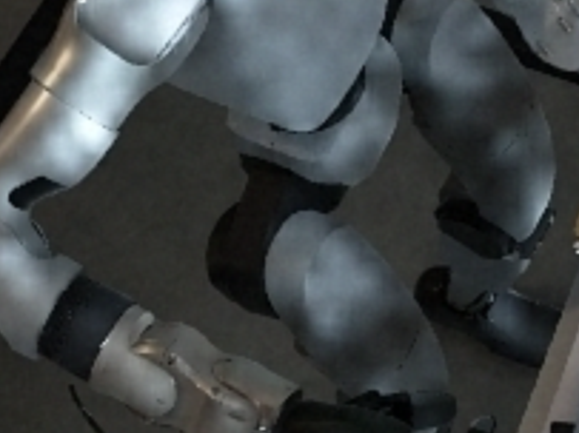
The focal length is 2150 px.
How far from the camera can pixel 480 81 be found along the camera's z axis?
183.2cm

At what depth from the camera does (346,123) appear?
5.603 ft

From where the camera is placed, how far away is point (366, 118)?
1.72 meters

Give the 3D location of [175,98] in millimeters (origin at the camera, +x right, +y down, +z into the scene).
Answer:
(-142, -148, 2694)

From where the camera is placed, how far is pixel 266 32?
145.1 cm

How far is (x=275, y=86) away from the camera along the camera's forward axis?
1520mm

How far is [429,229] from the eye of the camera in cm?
250.8

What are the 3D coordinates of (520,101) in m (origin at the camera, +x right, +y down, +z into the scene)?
(0.203, -0.101, 1.880)

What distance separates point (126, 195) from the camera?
8.664 feet

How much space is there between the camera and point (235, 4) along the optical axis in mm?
1411

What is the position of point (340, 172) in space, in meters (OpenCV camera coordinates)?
(0.041, -0.035, 1.721)

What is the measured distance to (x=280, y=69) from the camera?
1.50 metres
